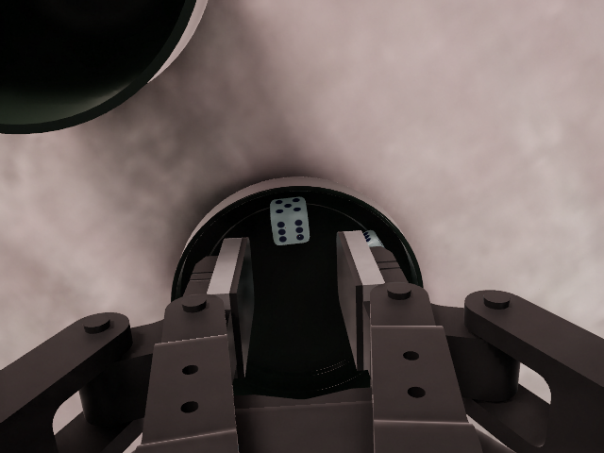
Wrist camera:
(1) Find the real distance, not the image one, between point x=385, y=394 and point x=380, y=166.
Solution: Between point x=385, y=394 and point x=380, y=166, the distance is 11.4 centimetres.
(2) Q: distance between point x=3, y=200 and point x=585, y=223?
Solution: Point x=3, y=200 and point x=585, y=223 are 19.5 centimetres apart.
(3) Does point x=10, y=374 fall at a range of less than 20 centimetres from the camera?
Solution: yes
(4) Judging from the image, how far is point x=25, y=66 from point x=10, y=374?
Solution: The estimated distance from point x=10, y=374 to point x=25, y=66 is 8.8 centimetres.
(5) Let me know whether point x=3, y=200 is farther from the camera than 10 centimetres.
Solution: yes
